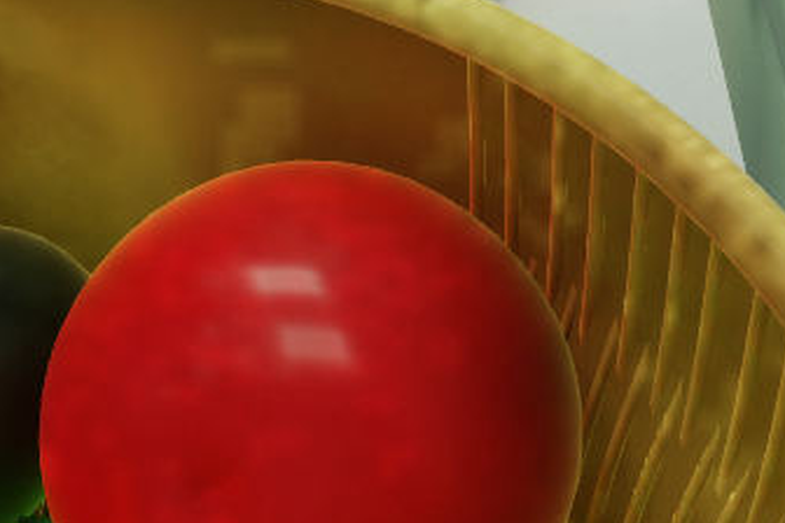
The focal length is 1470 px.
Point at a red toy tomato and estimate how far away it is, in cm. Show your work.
Pixel: (260, 447)
Edge pixels: (40, 430), (581, 430)
Apparent size = 581 - 40 = 541 px
True size ≈ 6.9 cm
Distance = focal length · true size / apparent size = 1470 · 6.9 / 541 = 18.7 cm
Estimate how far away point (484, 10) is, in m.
0.189
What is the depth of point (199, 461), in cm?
17.5
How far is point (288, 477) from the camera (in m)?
0.170
